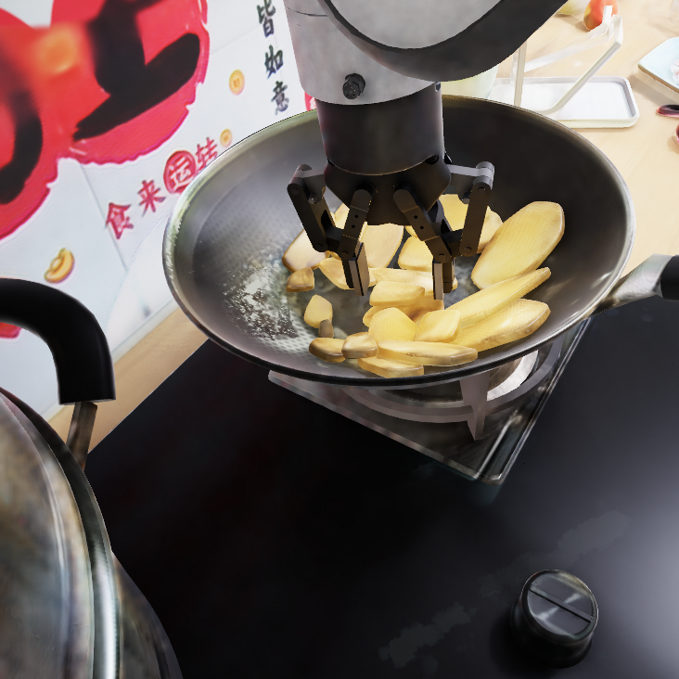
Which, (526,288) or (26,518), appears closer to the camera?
(26,518)

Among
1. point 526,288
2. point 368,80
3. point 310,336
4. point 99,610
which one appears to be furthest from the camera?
point 310,336

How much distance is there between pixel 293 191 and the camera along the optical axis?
0.426 m

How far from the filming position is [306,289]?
501 mm

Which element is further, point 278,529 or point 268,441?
point 268,441

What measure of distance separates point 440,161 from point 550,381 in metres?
0.208

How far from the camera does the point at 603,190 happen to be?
438mm

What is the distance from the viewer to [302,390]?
51.5 centimetres

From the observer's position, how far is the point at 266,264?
0.506 m

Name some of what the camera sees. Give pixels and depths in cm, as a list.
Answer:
- potato slice [393, 294]: 48.1 cm

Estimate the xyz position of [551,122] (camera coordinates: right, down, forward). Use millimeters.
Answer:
(164, -167, 486)

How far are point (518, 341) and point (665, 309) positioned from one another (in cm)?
22.8

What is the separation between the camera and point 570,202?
0.464 meters

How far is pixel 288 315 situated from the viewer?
18.90 inches

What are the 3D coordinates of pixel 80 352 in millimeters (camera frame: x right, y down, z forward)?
(-99, 5, 241)

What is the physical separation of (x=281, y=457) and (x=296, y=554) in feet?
0.256

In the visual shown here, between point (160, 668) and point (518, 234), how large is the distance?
1.219 feet

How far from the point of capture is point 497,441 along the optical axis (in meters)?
0.466
